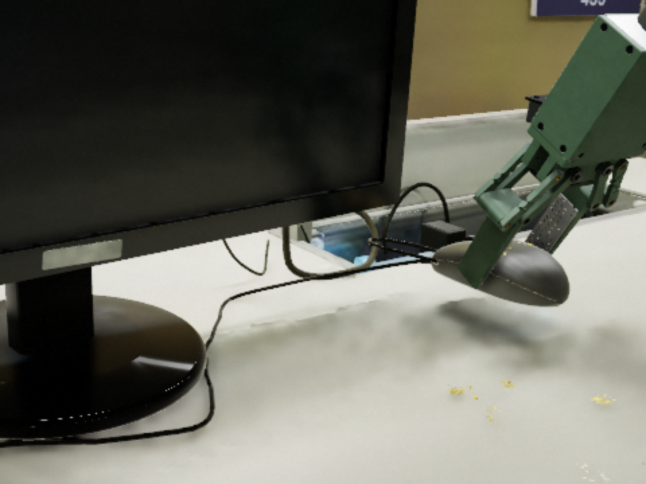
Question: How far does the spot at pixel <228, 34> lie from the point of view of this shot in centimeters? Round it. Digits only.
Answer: 60

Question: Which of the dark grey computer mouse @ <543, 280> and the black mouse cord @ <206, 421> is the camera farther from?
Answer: dark grey computer mouse

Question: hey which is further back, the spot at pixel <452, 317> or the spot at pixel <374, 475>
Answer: spot at pixel <452, 317>

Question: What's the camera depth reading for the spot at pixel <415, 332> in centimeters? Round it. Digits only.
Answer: 71

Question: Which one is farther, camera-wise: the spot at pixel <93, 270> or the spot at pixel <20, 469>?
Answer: spot at pixel <93, 270>

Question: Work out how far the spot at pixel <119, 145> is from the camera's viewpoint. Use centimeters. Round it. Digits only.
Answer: 57

